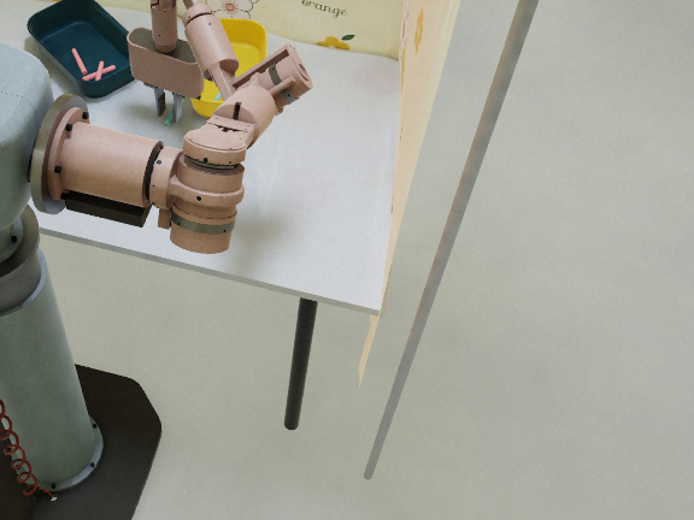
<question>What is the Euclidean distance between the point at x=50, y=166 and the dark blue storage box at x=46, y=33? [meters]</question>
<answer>0.91</answer>
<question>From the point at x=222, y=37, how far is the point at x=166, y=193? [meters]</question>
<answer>0.46</answer>
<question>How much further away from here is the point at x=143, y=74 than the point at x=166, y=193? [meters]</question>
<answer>0.57</answer>
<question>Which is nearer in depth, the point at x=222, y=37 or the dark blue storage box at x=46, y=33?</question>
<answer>point at x=222, y=37</answer>
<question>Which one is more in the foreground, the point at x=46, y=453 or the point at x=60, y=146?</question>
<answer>point at x=60, y=146</answer>
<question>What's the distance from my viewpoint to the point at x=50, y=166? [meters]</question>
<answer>1.24</answer>
